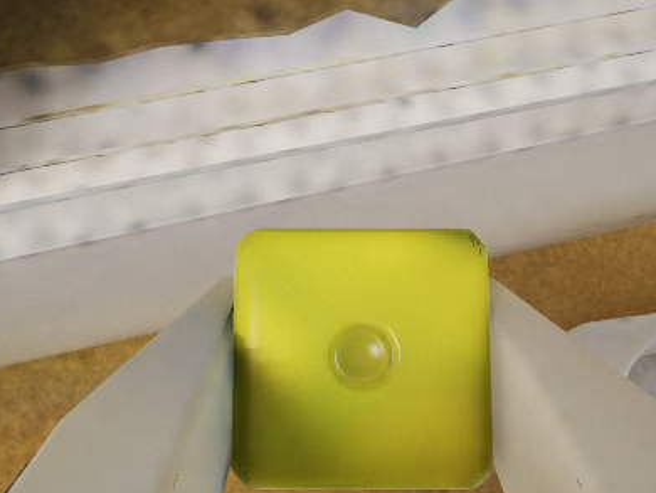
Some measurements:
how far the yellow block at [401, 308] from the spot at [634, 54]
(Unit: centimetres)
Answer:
15.3 cm
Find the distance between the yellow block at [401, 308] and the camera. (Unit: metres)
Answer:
0.079 m
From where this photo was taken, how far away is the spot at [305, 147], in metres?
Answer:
0.183 m
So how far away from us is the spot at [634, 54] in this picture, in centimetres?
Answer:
18.7 cm
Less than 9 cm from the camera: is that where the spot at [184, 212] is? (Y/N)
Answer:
N
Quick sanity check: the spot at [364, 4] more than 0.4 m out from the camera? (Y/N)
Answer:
N
